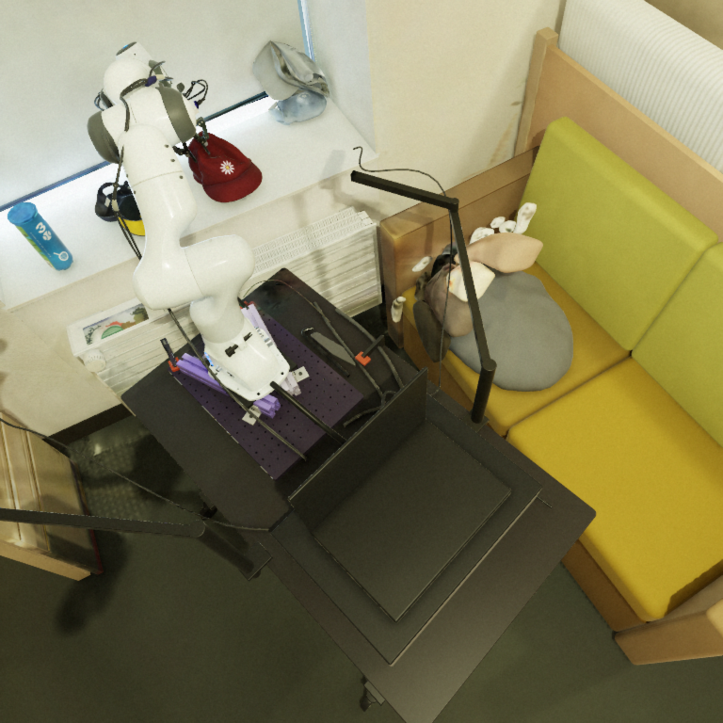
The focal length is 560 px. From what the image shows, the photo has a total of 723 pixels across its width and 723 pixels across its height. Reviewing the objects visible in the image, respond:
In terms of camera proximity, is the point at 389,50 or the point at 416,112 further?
the point at 416,112

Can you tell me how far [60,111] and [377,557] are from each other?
5.167 ft

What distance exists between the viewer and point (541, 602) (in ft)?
6.026

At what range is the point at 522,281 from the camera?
1861 mm

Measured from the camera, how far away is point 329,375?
1.465m

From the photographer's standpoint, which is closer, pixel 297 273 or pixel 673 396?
pixel 673 396

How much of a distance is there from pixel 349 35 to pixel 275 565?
1.459 meters

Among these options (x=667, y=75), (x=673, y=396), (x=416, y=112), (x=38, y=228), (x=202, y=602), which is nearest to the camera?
(x=667, y=75)

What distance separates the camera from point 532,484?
120.3 centimetres

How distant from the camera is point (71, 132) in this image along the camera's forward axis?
1734 mm

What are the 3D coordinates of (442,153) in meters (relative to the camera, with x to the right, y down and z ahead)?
(0.290, -0.740, 1.991)

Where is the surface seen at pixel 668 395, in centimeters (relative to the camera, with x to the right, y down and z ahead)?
(93.8, 10.5, 170.3)

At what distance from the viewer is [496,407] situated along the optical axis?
1733 millimetres

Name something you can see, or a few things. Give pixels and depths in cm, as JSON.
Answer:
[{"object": "grey cap", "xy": [285, 80], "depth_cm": 192.7}, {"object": "blue tennis ball can", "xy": [47, 243], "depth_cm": 159.3}, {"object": "blue-grey cap", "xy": [300, 108], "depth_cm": 192.8}, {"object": "laptop", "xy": [414, 504], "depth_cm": 118.1}, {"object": "maroon cap", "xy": [226, 175], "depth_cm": 175.0}]

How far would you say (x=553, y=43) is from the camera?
172.3 centimetres

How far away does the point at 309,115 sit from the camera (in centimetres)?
194.6

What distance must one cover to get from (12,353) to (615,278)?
1903mm

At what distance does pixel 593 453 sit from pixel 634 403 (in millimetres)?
220
